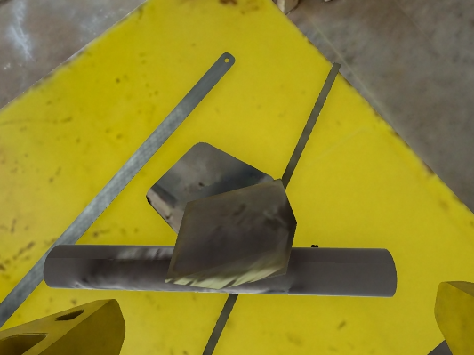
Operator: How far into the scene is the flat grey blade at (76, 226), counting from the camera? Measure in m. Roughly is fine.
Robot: 0.23 m.
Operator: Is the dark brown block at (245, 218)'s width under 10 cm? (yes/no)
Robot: Yes.
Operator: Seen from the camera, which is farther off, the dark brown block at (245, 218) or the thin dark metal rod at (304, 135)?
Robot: The thin dark metal rod.
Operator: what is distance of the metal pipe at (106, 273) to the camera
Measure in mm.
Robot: 191 mm.
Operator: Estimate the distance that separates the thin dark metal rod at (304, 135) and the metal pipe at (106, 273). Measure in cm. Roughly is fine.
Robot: 17 cm.
